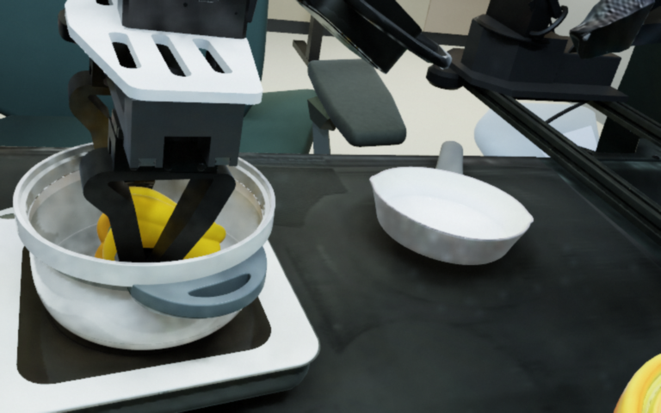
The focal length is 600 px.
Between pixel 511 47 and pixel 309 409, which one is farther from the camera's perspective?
pixel 511 47

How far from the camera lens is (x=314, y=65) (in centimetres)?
92.0

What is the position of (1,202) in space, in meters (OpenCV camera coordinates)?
(-0.226, -0.003, 0.411)

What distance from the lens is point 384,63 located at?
0.848ft

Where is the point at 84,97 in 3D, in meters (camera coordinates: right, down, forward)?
(-0.112, -0.050, 0.273)

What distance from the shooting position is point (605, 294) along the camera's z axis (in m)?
0.426

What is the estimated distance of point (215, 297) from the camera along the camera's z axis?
235mm

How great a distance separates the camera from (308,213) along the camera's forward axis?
45.9cm

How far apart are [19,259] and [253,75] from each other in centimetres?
18.7

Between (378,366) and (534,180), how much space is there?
1.039 feet

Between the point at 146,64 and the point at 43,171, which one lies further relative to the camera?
the point at 43,171

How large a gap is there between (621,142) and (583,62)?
0.130m

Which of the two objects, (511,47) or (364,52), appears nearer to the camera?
(364,52)

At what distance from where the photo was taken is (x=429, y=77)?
31.02 inches

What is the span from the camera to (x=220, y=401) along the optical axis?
27.5cm

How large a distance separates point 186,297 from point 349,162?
1.096ft

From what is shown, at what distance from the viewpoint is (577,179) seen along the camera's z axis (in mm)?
595
